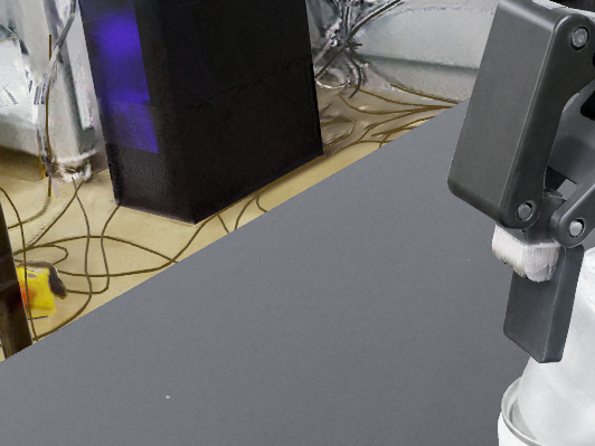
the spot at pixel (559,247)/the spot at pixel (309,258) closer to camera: the spot at pixel (559,247)
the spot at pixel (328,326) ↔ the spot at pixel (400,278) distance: 75mm
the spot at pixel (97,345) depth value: 890mm
